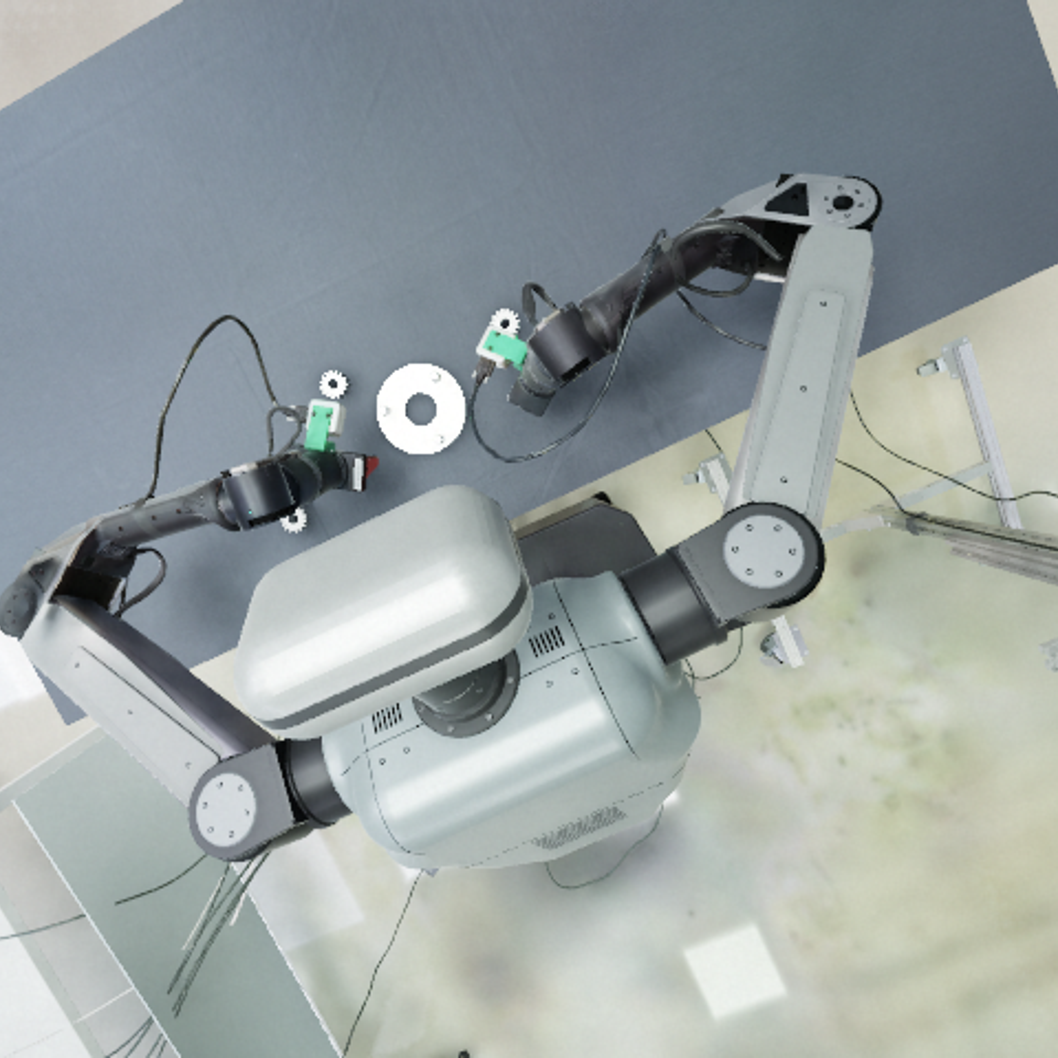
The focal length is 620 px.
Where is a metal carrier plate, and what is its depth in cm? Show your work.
Location: (448, 411)
Edge pixels: (420, 364), (420, 453)
Size in the image = 453 - 364 = 89 px
Actual size ~ 13.5 cm
Depth = focal length * actual size / size in the image = 620 * 13.5 / 89 = 94.0 cm
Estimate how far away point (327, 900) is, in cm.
208.8
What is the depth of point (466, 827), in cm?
47.7
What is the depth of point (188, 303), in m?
0.957
